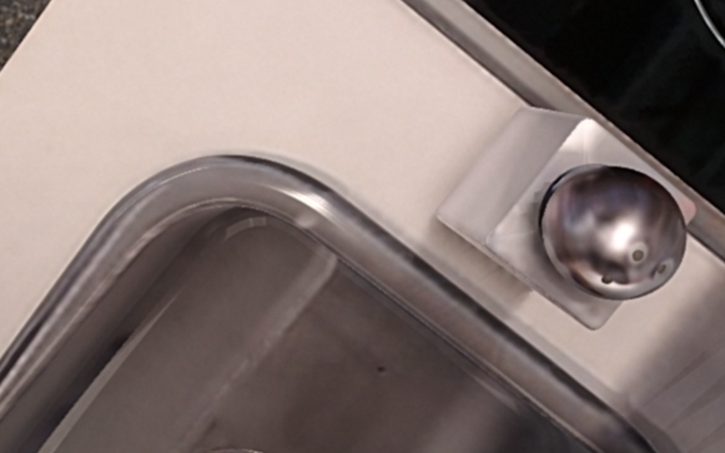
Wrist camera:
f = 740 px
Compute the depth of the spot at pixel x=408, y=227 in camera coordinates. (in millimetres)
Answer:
209 mm
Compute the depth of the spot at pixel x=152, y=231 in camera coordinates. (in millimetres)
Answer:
203 mm
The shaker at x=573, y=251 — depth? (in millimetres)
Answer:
126 mm
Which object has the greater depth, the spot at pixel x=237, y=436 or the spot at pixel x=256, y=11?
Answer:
the spot at pixel x=237, y=436
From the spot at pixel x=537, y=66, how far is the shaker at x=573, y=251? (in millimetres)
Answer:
88 mm
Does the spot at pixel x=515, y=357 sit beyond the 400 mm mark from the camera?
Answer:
no
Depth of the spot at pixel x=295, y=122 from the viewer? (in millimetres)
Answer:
204 mm
